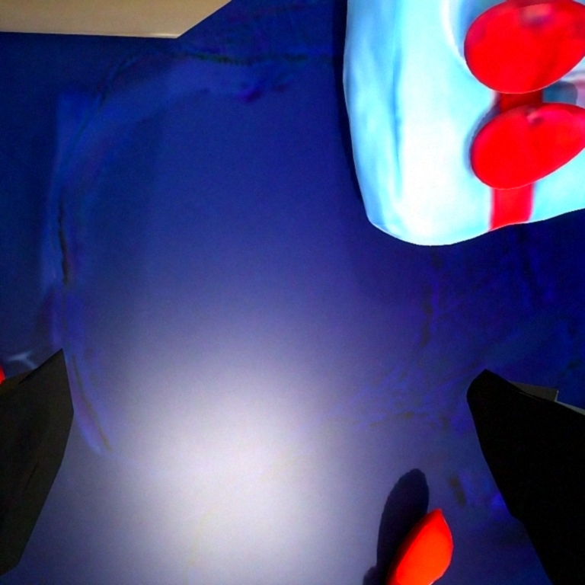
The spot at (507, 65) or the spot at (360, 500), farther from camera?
The spot at (360, 500).
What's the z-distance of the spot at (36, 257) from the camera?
16.9 inches.
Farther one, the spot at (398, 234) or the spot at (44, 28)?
The spot at (398, 234).
